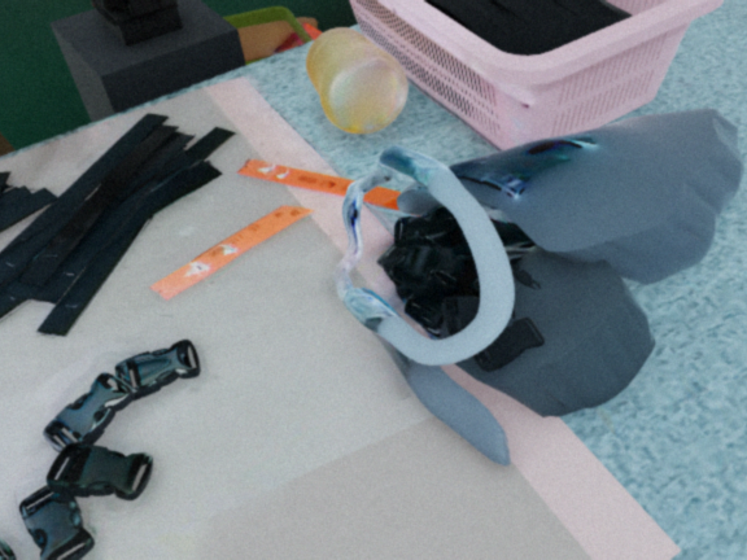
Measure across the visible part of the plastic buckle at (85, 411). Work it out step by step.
Real size ≈ 2.4 cm
Opposite edges: (75, 401), (105, 430)
Size in pixels = √((105 - 75)² + (430 - 401)²) = 42 px
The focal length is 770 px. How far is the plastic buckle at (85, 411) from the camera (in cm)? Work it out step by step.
Distance from the camera = focal length × real size / size in pixels = 770 × 2.4 / 42 = 44.0 cm
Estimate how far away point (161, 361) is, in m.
0.45
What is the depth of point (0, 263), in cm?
51.9
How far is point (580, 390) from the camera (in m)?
0.42
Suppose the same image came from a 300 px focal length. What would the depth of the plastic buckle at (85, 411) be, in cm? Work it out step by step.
Distance from the camera = focal length × real size / size in pixels = 300 × 2.4 / 42 = 17.1 cm
